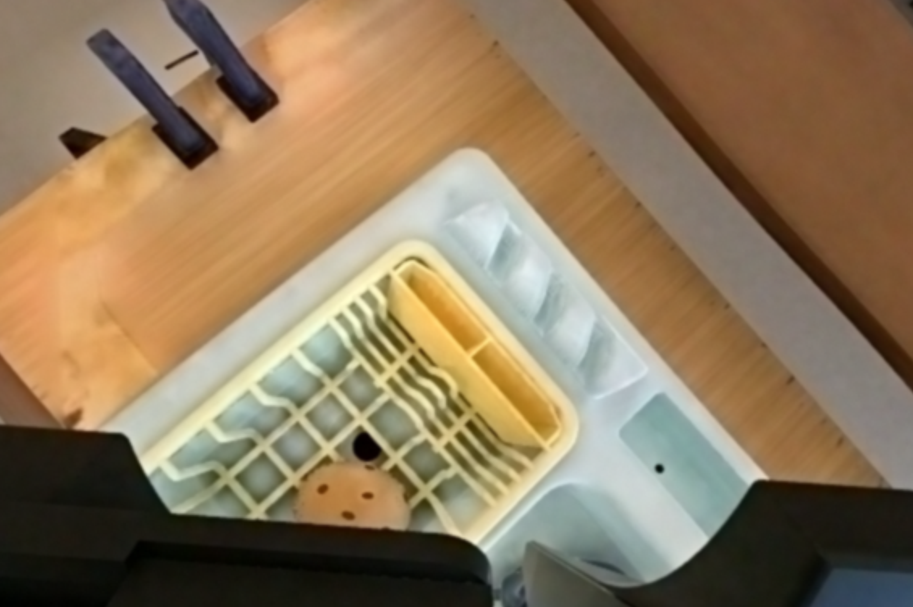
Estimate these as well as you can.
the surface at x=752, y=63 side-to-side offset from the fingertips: Right: 16 cm.
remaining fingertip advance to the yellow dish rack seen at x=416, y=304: 11 cm.
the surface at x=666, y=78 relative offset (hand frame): Right: 11 cm, then up: 13 cm, then forward: 19 cm.
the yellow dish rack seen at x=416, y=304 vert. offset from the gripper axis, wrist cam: Up: 4 cm.
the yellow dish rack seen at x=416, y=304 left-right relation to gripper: Left.
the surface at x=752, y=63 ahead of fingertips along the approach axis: 20 cm.
